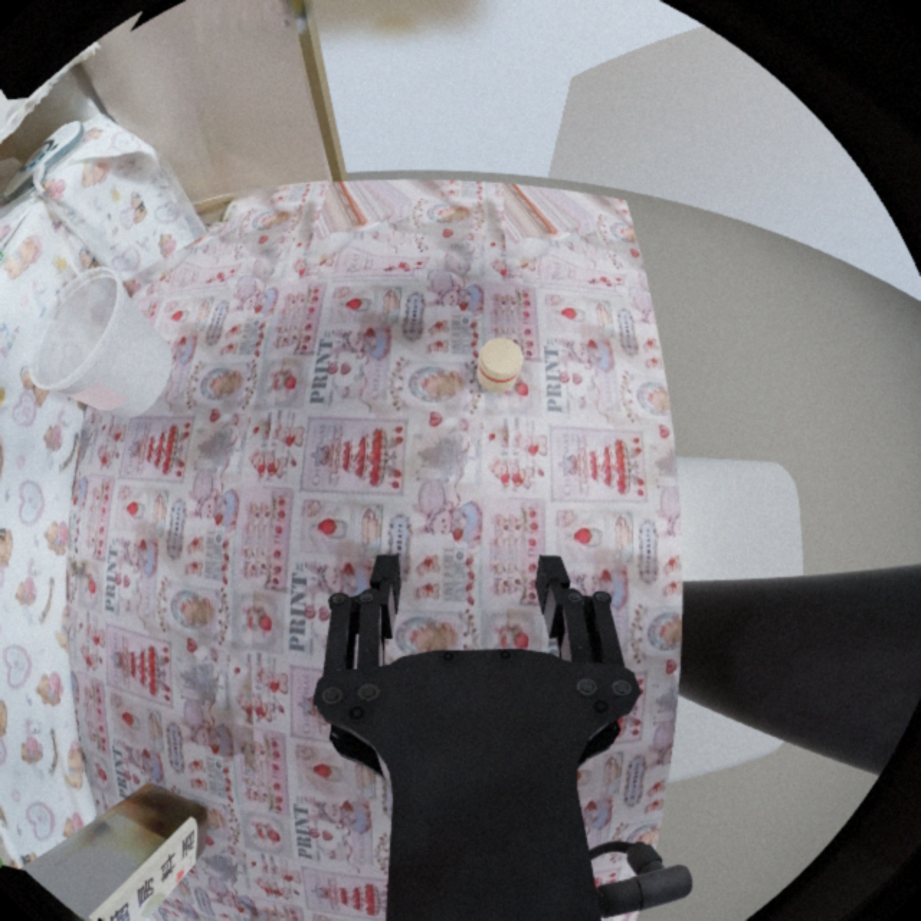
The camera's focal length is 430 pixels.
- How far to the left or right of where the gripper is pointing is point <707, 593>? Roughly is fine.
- right: 0.23 m
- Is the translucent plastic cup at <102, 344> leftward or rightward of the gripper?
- left
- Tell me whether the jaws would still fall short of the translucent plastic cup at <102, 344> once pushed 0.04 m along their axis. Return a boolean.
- true
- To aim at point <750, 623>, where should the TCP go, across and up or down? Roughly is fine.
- right: 0.21 m and down: 0.10 m
